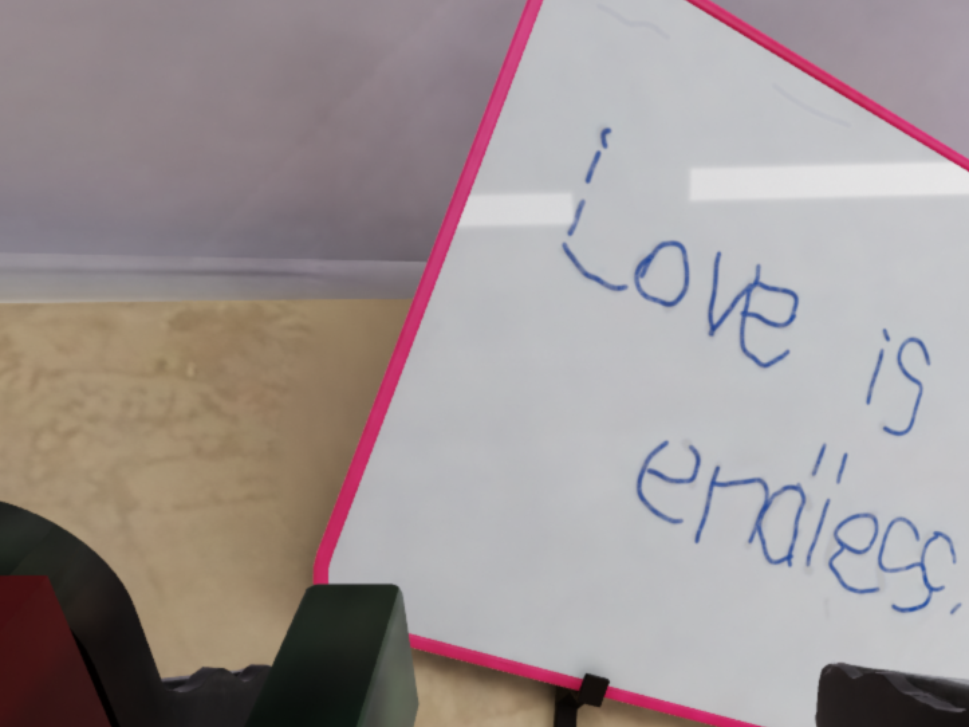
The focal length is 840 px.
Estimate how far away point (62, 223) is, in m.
0.410
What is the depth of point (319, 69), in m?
0.411
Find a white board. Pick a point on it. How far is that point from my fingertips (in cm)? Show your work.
Where the fingertips would meet: pixel (553, 651), depth ≈ 14.0 cm
White board: pixel (704, 502), depth ≈ 38.4 cm
Forward = object depth − fingertip depth = 38.4 − 14.0 = 24.4 cm
Right of the fingertips ≈ 5.7 cm
Down from the fingertips ≈ -0.3 cm
Distance = √(forward² + right² + down²) = √(24.4² + 5.7² + (-0.3)²) = 25.1 cm
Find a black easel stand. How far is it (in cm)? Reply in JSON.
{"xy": [564, 703], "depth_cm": 38.7}
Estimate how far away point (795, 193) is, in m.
0.383
